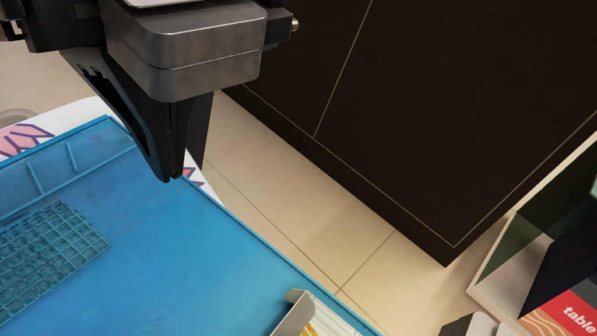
[INFO] point (91, 113) depth value: 37cm.
[INFO] distance camera to point (56, 48): 15cm.
[INFO] point (0, 223) depth: 28cm.
